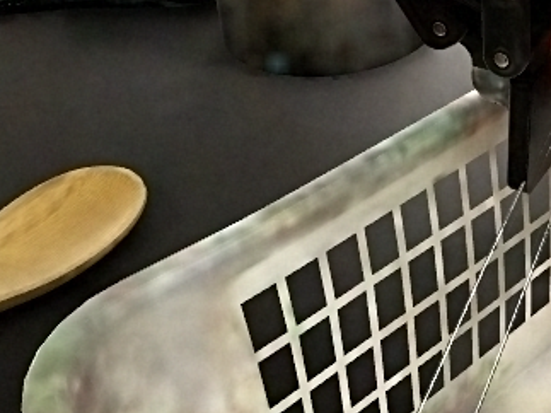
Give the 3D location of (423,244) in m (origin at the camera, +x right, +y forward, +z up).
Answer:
(0.044, 0.303, -0.012)

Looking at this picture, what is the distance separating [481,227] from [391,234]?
3.9cm

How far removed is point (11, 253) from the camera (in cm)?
45.5

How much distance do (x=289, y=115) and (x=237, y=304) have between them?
0.922ft

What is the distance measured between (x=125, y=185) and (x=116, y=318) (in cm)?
23.6

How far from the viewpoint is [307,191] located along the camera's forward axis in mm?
272

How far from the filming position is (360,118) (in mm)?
525

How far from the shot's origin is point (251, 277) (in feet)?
0.87

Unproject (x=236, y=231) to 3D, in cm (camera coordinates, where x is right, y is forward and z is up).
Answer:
(-1.0, 26.1, -0.6)

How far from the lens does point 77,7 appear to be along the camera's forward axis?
67.2cm

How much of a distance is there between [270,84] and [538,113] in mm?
305

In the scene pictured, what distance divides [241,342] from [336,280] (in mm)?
157

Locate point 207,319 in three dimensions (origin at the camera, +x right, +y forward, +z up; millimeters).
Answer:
(-17, 260, -28)

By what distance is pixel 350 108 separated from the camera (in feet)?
1.75

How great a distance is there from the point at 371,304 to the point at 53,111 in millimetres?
317

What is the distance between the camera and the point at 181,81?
22.78 inches

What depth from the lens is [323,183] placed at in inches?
10.79

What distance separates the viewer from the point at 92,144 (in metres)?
0.53
